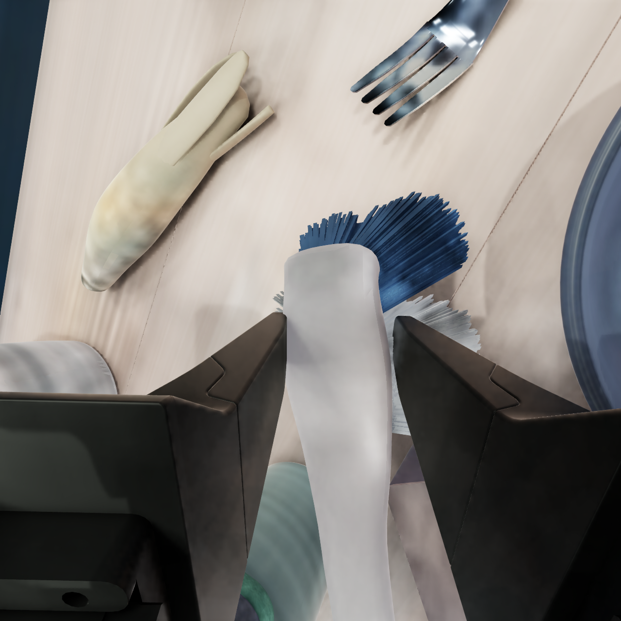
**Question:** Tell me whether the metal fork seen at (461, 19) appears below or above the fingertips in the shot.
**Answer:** above

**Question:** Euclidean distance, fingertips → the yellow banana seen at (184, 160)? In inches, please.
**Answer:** 5

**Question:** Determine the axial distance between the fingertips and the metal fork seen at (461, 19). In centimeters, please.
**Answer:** 8

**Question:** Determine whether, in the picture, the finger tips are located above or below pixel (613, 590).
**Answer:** above

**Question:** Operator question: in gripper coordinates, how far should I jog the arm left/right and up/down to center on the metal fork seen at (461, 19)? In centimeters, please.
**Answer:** right: 5, up: 8

